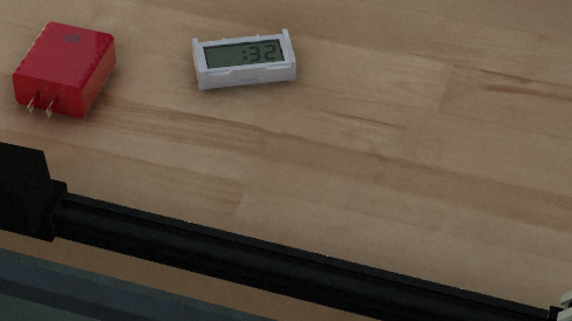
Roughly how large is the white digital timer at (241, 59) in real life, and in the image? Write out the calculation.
Actual size ≈ 6.4 cm
Edges: (194, 64), (294, 54)
Apparent size = √((294 - 194)² + (64 - 54)²) = 100 px
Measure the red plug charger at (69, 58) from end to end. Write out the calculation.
Actual size ≈ 6.1 cm
Edges: (40, 108), (87, 29)
Apparent size = √((87 - 40)² + (108 - 29)²) = 92 px
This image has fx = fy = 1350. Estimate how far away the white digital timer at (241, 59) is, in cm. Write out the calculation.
Depth = focal length × actual size / apparent size = 1350 × 6.4 / 100 = 86.4 cm
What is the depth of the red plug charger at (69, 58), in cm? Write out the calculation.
Depth = focal length × actual size / apparent size = 1350 × 6.1 / 92 = 89.5 cm
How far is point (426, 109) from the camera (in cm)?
83.9
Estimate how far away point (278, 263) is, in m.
0.728
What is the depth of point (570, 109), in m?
0.832
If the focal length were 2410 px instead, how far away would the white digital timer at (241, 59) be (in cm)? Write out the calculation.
Depth = focal length × actual size / apparent size = 2410 × 6.4 / 100 = 154.2 cm
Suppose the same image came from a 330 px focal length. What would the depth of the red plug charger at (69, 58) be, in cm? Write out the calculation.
Depth = focal length × actual size / apparent size = 330 × 6.1 / 92 = 21.9 cm
